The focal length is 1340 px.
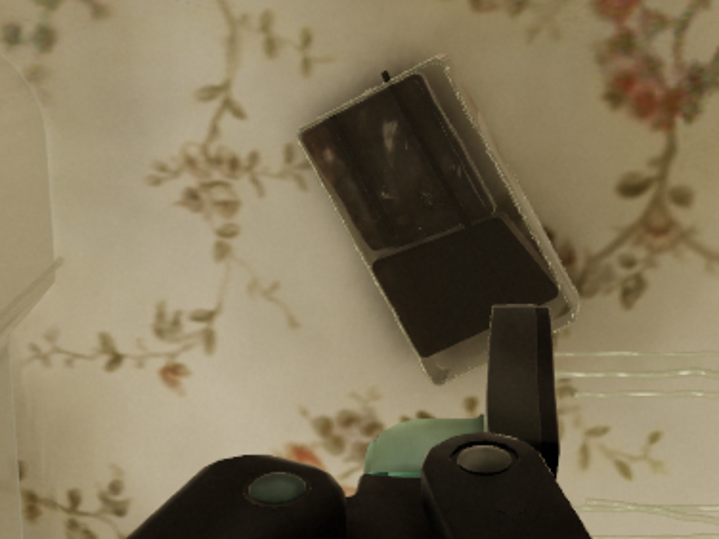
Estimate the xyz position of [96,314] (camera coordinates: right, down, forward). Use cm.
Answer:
(-7.0, 1.2, 37.0)

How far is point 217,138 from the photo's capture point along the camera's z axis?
0.348m

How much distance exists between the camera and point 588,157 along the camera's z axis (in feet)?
1.093

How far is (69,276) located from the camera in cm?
36.8

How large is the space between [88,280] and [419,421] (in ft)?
0.789

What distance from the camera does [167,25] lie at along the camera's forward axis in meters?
0.348

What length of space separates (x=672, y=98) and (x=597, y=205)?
0.033 m

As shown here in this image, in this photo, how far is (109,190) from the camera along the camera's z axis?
1.179 feet

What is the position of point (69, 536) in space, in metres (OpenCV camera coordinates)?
(-0.082, 0.076, 0.396)

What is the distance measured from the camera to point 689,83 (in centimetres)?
32.6

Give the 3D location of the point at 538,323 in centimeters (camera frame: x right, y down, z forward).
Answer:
(2.1, 0.6, 15.6)

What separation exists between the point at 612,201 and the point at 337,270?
74 mm

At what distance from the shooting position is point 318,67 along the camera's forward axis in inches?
13.34

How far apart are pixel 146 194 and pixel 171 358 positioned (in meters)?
0.046

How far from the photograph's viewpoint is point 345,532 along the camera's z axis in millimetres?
119

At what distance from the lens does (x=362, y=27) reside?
335 mm
